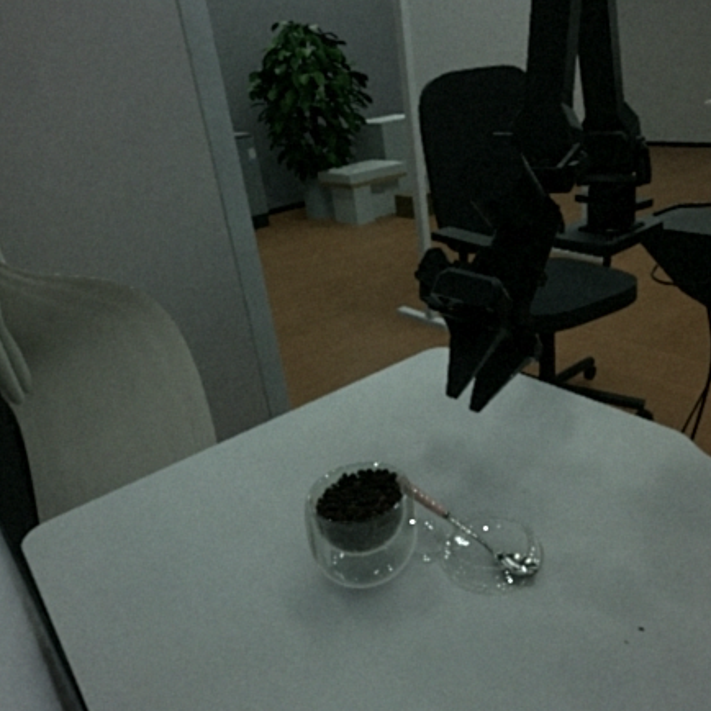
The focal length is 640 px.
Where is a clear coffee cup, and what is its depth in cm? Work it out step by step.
Position in the image: (343, 562)
Edge pixels: (347, 465), (392, 577)
Apparent size = sqrt((392 - 347)^2 + (577 - 465)^2) = 121 px
Actual size ≈ 10.6 cm
Distance = focal length * actual size / apparent size = 640 * 10.6 / 121 = 56.1 cm
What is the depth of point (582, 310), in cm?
179.3
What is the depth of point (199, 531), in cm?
64.2
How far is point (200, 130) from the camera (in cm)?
161.2
